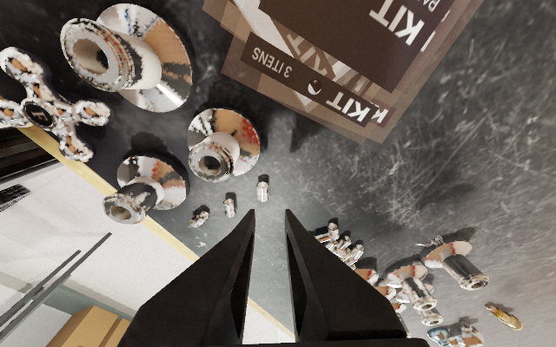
Query: How wide is the chrome fitting at (237, 139), so I know how far to open the claw?
Result: 5.6 centimeters.
Query: How far from the camera would you say the round chrome fitting at (140, 178) is?
Result: 13.0 centimeters.
